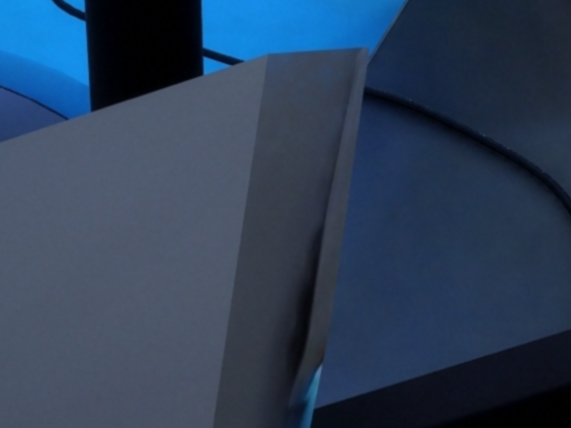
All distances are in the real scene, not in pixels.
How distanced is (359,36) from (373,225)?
617 millimetres

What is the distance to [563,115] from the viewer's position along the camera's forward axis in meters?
1.232

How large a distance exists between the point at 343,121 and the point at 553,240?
275 mm

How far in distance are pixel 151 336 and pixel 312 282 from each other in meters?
0.087

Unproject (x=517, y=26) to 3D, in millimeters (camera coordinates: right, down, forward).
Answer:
(90, -73, 1277)

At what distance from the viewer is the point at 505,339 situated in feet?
3.725

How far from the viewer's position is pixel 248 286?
867 millimetres

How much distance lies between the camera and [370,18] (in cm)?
180.7

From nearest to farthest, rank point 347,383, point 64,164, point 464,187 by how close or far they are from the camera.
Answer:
point 64,164
point 347,383
point 464,187

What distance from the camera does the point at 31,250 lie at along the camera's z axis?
0.824 m

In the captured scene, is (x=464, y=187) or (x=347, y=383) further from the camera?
(x=464, y=187)

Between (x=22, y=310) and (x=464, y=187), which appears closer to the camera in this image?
(x=22, y=310)

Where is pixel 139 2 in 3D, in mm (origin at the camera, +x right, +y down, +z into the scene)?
(-41, -60, 932)

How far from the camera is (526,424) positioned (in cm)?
100.7

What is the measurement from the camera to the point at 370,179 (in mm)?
1205

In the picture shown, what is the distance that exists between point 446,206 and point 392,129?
0.162 ft

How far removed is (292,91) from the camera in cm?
86.4

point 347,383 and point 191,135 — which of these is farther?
point 347,383

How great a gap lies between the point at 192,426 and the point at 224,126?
8.3 centimetres

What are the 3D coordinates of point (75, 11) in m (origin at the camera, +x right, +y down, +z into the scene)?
(-0.082, -0.080, 1.288)

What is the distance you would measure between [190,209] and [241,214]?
0.015m

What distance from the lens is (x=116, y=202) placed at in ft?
2.725

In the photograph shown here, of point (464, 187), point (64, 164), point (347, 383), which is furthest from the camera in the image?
point (464, 187)
